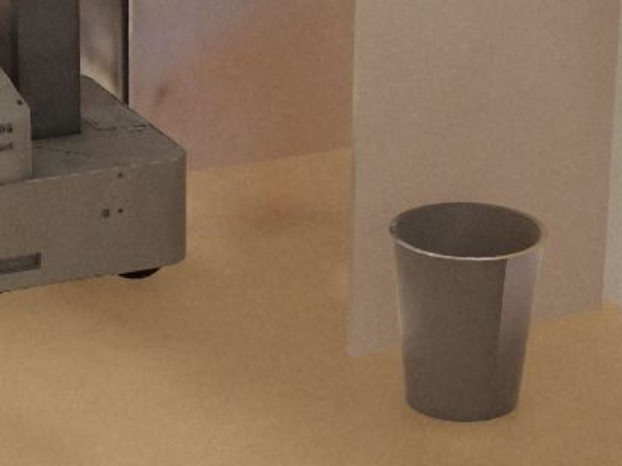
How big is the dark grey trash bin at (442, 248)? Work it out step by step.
Physical span ≈ 34.9 cm
Edges: (468, 202), (468, 422)
Apparent span = 422 - 202 = 220 px
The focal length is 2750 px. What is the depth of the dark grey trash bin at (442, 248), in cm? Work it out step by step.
Depth = focal length × physical span / apparent span = 2750 × 34.9 / 220 = 436.2 cm
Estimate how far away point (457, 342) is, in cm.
415.6
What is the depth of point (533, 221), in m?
4.250
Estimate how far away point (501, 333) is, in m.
4.167
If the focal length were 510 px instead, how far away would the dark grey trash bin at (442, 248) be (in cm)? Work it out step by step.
Depth = focal length × physical span / apparent span = 510 × 34.9 / 220 = 80.9 cm
